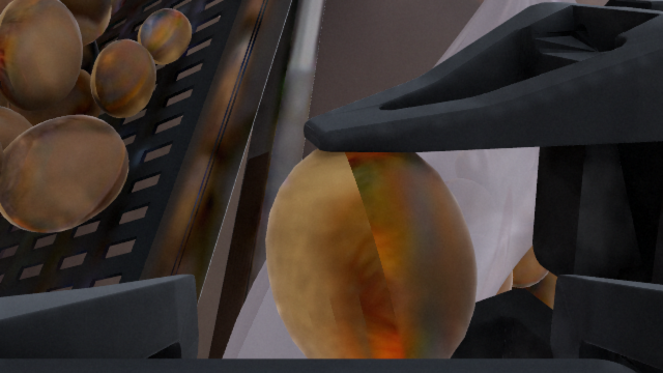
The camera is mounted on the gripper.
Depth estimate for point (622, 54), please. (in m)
The camera is 0.139 m from point (622, 54).

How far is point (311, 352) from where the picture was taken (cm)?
Maybe 14.6 cm.

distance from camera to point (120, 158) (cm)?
Point (120, 158) sits about 34.9 cm away.

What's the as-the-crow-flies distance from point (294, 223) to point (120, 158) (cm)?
Best guess: 22.9 cm.

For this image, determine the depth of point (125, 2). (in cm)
52.7 cm.

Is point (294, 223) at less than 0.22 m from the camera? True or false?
True

